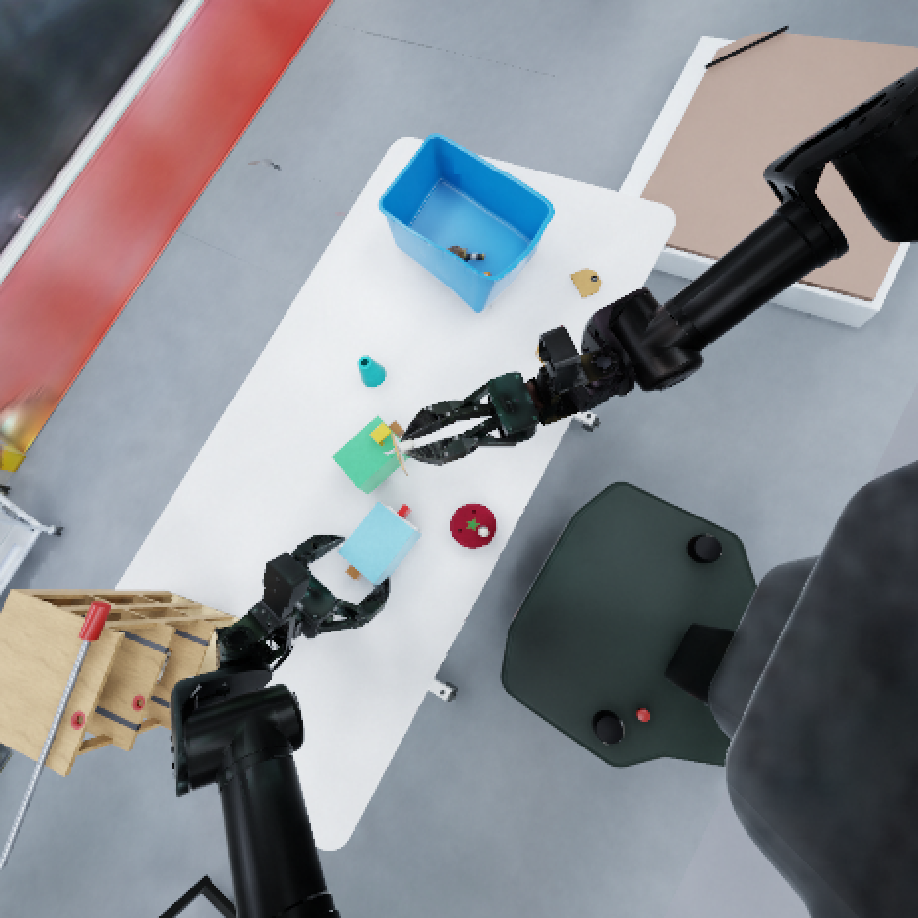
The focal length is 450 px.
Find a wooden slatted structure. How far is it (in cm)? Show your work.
Location: (102, 704)
Endpoints: (52, 768), (131, 589)
Apparent size = √((131 − 52)² + (768 − 589)²) = 196 px
Actual size ≈ 26.8 cm
Depth = focal length × actual size / apparent size = 450 × 26.8 / 196 = 61.5 cm
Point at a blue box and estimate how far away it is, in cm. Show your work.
Location: (389, 548)
Endpoints: (352, 578), (408, 507)
Apparent size = √((408 − 352)² + (578 − 507)²) = 90 px
Actual size ≈ 14.1 cm
Depth = focal length × actual size / apparent size = 450 × 14.1 / 90 = 70.5 cm
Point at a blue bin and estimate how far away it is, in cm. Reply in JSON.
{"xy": [482, 193], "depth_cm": 84.2}
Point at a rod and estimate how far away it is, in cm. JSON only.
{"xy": [90, 631], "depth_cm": 51.9}
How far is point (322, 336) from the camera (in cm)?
87.9
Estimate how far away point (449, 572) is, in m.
0.729
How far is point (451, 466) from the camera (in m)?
0.768
